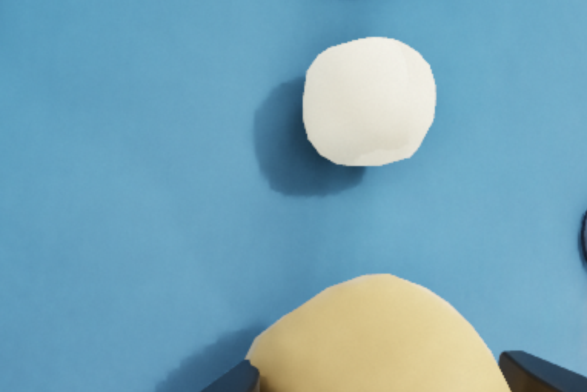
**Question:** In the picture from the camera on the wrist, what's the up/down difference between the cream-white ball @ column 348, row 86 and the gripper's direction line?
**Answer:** up: 5.5 centimetres

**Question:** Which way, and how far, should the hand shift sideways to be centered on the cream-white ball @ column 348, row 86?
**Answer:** left: 0.4 centimetres

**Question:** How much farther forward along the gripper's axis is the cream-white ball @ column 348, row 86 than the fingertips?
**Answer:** 2.7 centimetres

